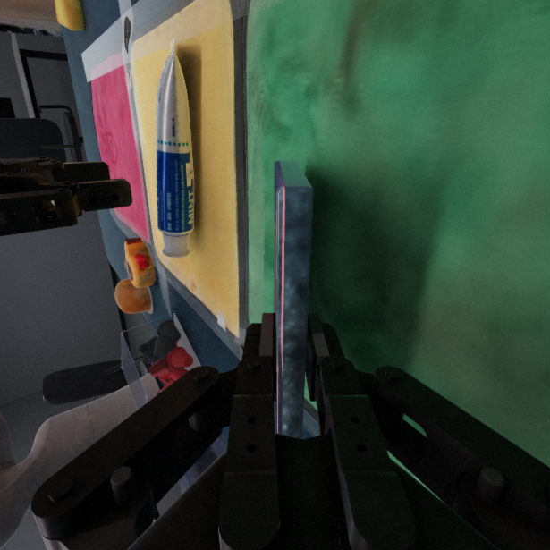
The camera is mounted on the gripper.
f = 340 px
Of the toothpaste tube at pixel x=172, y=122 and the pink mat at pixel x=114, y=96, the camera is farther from the pink mat.
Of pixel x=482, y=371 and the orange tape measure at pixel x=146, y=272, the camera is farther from the orange tape measure at pixel x=146, y=272.
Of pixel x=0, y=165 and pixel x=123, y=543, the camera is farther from pixel x=0, y=165.
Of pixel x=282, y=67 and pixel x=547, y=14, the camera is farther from pixel x=282, y=67.
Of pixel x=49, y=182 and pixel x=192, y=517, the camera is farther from pixel x=49, y=182.
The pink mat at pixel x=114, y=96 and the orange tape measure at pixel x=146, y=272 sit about 11 inches from each other.
